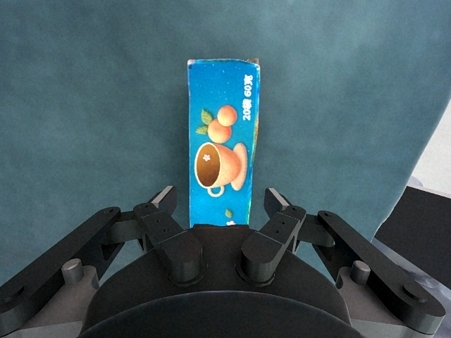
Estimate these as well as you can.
In the wrist camera image, what side-to-side and up-down translation aligns the tool tip with the point at (436, 241)?
A: 38 cm right, then 13 cm down
B: 38 cm right, then 13 cm up
C: 38 cm left, then 13 cm up
D: 38 cm left, then 13 cm down
A
In the end effector's frame, what displacement reaches the point at (446, 206)?
A: 40 cm left, then 7 cm up, then 9 cm forward
B: 40 cm left, then 7 cm down, then 9 cm forward
C: 40 cm right, then 7 cm up, then 9 cm forward
D: 40 cm right, then 7 cm down, then 9 cm forward
D
Right or left: which way to slide the gripper toward the point at (393, 211)?
A: left
B: right
B
